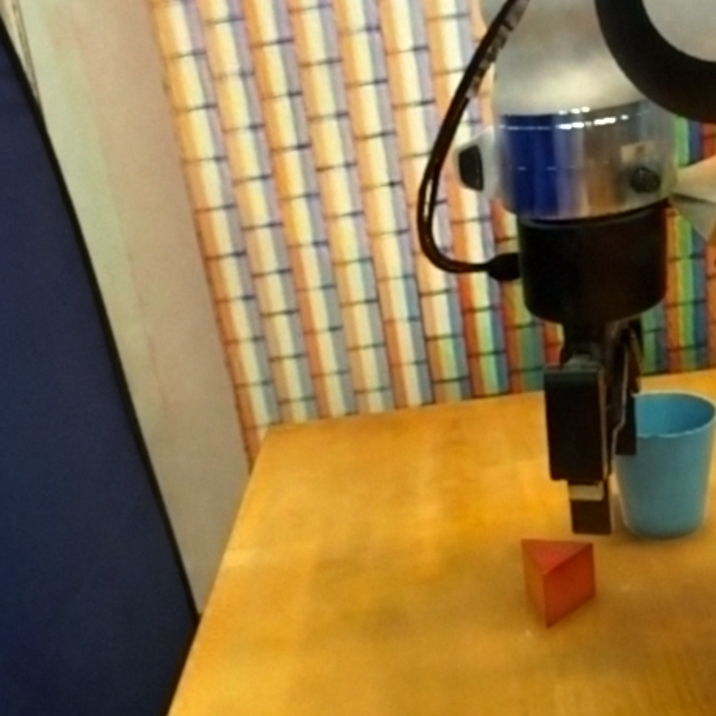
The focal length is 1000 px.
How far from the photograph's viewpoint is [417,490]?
0.81m

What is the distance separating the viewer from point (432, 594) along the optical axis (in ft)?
2.15

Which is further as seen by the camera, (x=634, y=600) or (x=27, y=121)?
(x=27, y=121)

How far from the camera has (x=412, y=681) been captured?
0.57 metres

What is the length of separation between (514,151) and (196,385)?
3.206 ft

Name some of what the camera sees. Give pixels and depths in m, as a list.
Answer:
- red triangular block [564, 567]: 0.592 m

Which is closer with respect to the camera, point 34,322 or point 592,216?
point 592,216

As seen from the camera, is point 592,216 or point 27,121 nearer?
point 592,216

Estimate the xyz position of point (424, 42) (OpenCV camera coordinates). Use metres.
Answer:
(0.063, -0.278, 0.951)

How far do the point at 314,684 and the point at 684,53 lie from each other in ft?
1.32

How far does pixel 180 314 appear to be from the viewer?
4.495 ft

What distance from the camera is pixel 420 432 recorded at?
0.92m

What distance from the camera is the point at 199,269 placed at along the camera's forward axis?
1.35 metres

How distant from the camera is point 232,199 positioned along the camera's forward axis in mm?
1000

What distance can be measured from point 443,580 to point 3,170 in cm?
50.0

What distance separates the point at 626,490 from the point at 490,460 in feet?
0.61

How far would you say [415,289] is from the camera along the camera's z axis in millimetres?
1011

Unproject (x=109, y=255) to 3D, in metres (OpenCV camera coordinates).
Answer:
(-0.314, -0.124, 1.351)
